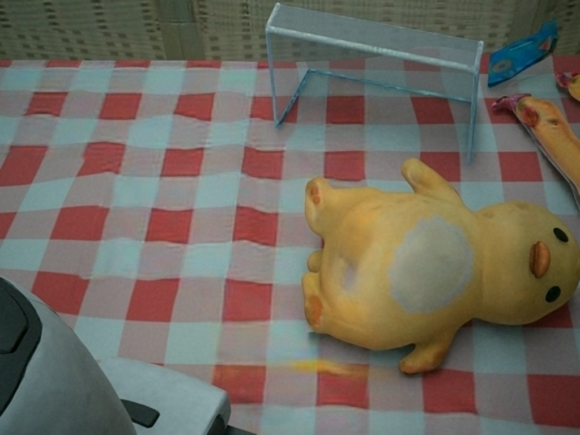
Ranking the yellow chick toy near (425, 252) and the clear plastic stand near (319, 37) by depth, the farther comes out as the clear plastic stand.
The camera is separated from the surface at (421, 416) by 54.4 centimeters.
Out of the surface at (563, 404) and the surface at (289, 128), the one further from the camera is the surface at (289, 128).
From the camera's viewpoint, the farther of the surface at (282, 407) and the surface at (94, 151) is the surface at (94, 151).
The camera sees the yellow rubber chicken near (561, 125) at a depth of 68.7 centimeters.
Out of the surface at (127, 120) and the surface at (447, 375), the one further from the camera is the surface at (127, 120).
